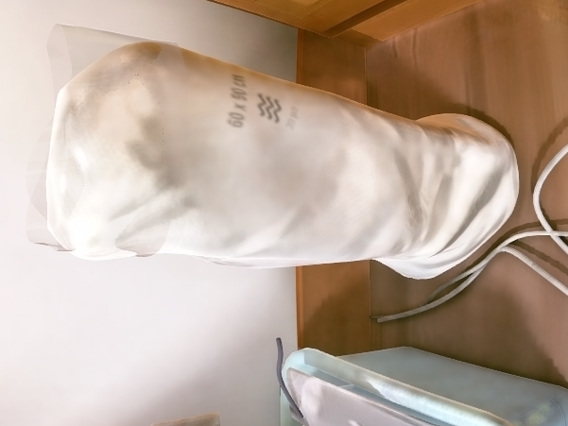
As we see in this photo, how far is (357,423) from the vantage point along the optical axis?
0.384 m

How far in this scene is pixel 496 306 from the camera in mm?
476

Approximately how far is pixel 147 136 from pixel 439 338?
45.7 centimetres

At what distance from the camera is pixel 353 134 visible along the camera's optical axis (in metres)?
0.328

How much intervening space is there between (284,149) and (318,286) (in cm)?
33.3

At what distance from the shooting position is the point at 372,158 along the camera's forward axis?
1.113ft

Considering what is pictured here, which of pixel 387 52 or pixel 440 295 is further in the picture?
pixel 387 52

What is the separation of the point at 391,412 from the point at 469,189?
225 mm

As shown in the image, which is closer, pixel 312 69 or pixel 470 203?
pixel 470 203

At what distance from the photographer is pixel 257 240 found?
0.980 feet

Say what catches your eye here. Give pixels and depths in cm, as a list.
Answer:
- tall white column (241,149): 27.0 cm

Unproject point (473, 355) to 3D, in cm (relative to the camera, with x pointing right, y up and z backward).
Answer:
(22.5, -17.6, -49.8)

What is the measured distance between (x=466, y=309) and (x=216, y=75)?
16.13 inches

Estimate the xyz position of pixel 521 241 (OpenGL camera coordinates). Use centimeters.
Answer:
(26.2, -3.3, -45.4)

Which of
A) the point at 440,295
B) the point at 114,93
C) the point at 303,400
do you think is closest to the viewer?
the point at 114,93

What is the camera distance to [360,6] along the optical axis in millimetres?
504

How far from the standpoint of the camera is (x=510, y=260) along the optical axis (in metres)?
0.464

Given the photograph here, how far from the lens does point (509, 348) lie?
45.7 cm
